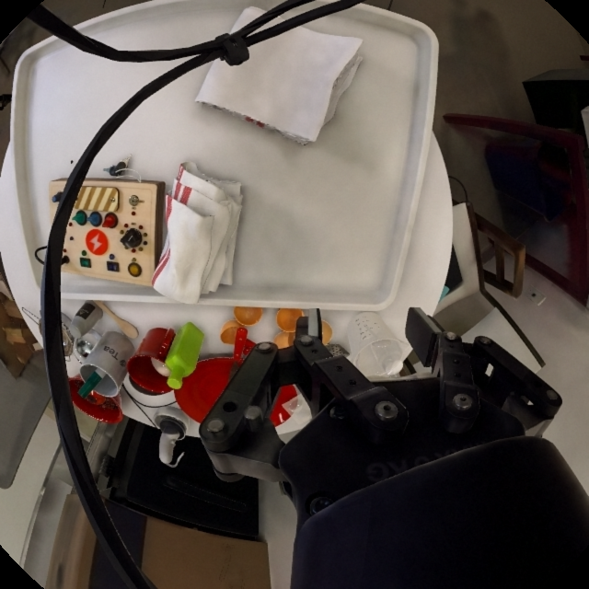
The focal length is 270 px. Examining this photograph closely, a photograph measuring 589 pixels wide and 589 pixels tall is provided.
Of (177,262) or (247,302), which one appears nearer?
(177,262)

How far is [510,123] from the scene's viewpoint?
0.52 metres

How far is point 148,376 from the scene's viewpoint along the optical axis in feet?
1.35

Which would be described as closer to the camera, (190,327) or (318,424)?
(318,424)

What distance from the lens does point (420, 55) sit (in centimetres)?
23.3

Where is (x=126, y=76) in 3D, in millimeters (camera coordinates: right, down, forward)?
(-226, -293, 221)

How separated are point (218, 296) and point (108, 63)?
0.40 meters

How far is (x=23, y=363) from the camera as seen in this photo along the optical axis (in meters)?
0.54

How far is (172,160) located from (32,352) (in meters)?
0.90

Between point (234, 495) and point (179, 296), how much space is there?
983 millimetres

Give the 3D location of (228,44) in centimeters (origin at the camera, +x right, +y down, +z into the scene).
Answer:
(-2.7, -10.1, 7.2)

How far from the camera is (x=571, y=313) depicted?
0.67 m

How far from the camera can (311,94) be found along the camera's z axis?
0.24 meters

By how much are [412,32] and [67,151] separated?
52.4cm

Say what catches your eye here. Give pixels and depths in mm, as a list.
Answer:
- white towel (191,218): 261 mm
- chair (501,326): 779 mm

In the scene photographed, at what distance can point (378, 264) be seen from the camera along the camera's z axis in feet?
1.31

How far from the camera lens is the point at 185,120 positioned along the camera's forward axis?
0.27 m

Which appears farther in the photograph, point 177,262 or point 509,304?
point 509,304
